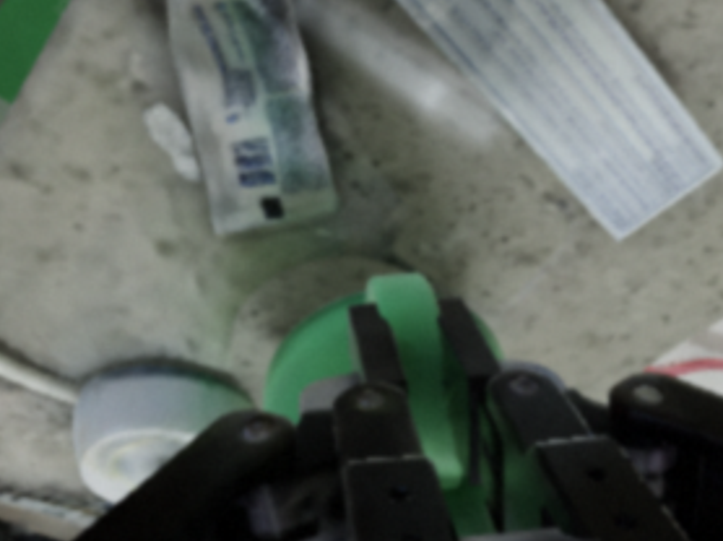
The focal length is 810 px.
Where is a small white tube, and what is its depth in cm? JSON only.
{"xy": [256, 68], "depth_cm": 20.2}
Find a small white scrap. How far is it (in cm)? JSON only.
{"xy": [165, 136], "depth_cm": 22.2}
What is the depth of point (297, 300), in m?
0.258
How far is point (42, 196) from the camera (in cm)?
23.1
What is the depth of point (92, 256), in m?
0.243
